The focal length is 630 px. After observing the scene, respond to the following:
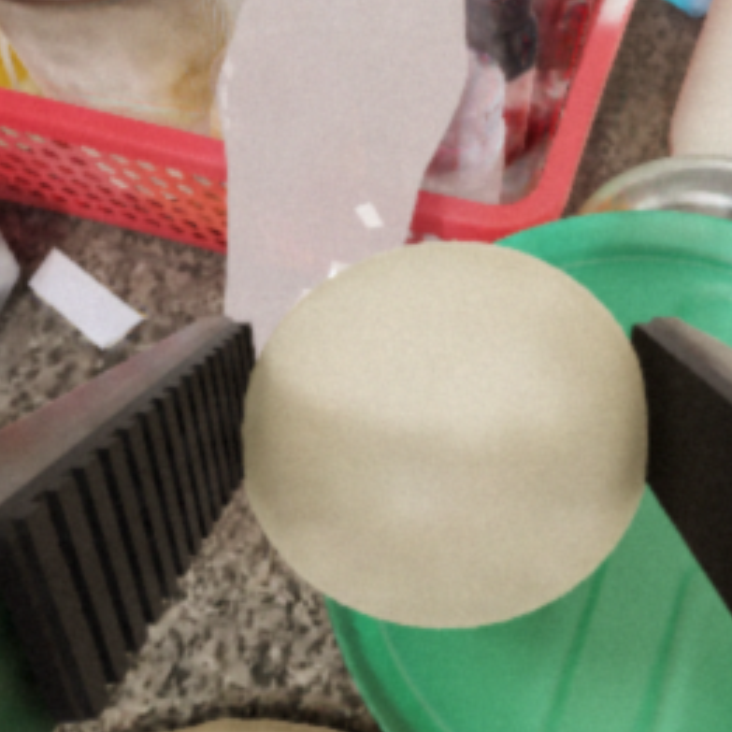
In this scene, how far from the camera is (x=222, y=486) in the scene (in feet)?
0.287

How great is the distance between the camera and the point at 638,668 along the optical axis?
12.3cm

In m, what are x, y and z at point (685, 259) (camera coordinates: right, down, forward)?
(0.093, -0.026, 0.174)

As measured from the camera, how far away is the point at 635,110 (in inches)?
18.18

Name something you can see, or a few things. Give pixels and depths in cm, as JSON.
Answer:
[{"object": "dough ball", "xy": [497, 368], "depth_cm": 8.1}, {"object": "white paper label", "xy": [79, 290], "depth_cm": 43.5}]

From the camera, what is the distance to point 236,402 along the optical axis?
0.314 feet

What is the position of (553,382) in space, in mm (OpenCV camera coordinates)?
(26, 4, 81)

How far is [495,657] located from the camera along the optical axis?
0.129 meters

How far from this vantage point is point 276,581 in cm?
32.8

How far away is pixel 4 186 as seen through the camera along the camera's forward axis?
0.460 m

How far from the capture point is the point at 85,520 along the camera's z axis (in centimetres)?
5.4
